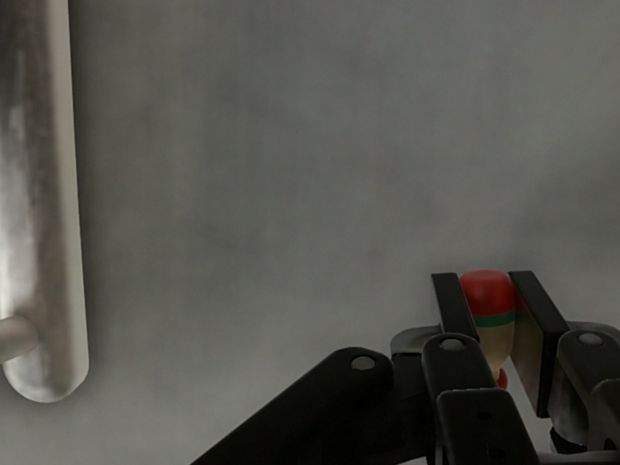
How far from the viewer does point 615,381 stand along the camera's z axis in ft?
0.336

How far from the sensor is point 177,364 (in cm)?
21.1

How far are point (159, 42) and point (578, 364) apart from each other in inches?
5.34

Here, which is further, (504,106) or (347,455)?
(504,106)

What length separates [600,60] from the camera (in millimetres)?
175

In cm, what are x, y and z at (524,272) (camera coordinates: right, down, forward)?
(5.6, 1.0, 16.4)

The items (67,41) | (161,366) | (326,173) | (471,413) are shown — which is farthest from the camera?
(161,366)

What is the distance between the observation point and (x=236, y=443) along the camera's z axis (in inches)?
3.98

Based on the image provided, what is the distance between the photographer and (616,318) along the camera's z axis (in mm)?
199

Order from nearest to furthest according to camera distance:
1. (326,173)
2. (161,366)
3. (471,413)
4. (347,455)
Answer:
(471,413)
(347,455)
(326,173)
(161,366)

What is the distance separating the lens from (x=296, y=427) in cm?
10.4

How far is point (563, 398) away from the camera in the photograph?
0.415 feet

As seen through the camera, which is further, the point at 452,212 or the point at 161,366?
the point at 161,366

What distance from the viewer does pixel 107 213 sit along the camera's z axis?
0.197m

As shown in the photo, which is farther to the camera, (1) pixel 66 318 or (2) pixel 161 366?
(2) pixel 161 366

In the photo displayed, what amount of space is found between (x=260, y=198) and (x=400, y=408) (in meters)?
0.090

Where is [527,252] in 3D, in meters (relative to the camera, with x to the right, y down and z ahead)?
(0.067, 0.006, 0.194)

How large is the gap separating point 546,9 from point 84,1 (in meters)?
0.125

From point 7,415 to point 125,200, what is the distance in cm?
8.7

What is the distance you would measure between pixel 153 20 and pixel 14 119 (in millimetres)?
45

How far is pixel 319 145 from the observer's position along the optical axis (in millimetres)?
187

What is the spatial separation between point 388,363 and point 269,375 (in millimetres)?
97

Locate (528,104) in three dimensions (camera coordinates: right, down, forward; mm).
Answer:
(63, -37, 180)
